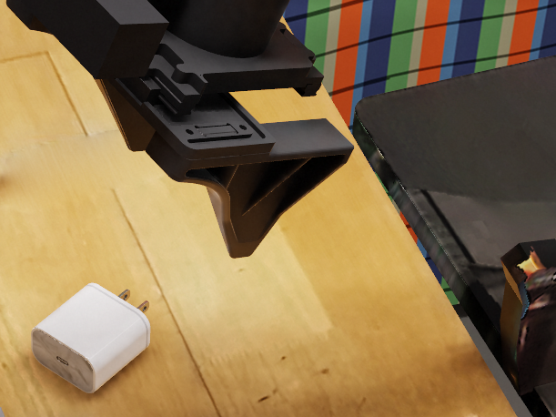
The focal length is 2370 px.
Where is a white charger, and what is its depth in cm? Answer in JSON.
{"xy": [108, 329], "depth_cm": 117.6}
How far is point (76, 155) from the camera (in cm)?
130.6
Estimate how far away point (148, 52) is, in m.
0.89
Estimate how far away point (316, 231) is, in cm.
127.8
